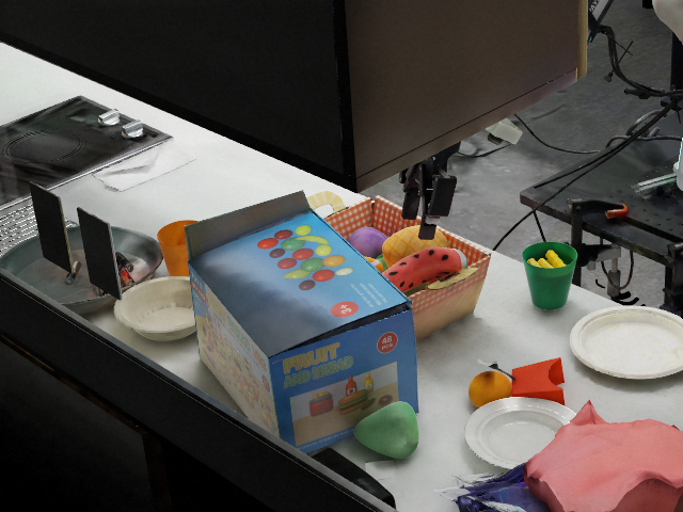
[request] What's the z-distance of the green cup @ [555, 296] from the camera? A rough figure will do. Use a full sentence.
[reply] The camera is separated from the green cup @ [555, 296] by 2.1 m.
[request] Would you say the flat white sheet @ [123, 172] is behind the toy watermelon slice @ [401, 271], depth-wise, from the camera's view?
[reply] yes
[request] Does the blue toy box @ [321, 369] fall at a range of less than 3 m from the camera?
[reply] yes
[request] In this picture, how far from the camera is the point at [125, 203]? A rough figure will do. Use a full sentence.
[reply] The scene depth at the point at [125, 203] is 2.5 m.
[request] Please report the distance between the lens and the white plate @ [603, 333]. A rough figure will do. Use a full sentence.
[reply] The estimated depth of the white plate @ [603, 333] from the camera is 2.0 m.
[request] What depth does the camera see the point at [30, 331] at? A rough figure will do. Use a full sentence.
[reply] In this image, the depth of the point at [30, 331] is roughly 2.1 m.
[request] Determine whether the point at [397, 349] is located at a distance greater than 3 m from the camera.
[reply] no
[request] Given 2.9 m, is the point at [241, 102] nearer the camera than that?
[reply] yes
